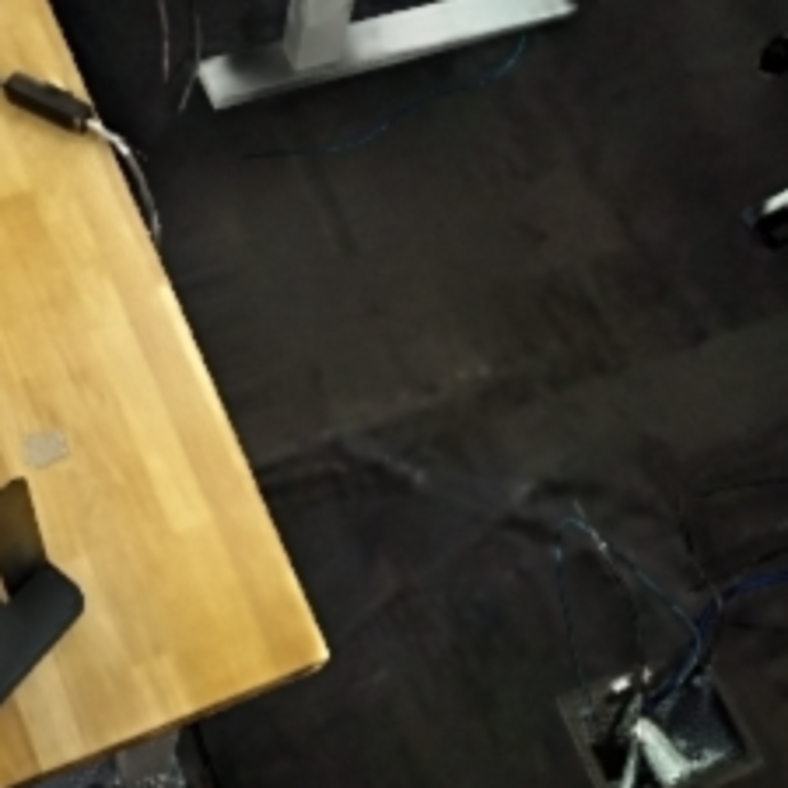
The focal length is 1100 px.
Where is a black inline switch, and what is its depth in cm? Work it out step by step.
Position in the image: (43, 92)
Edge pixels: (3, 81), (87, 120)
Size in the image = sqrt((87 - 3)**2 + (120 - 81)**2) = 93 px
True size ~ 6.7 cm
Distance from the camera = focal length * true size / size in the image = 1100 * 6.7 / 93 = 79.2 cm
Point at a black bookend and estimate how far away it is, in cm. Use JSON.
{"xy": [5, 639], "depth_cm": 63.9}
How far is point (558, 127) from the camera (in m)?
1.794
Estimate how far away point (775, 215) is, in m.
1.704
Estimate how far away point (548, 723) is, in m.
1.398
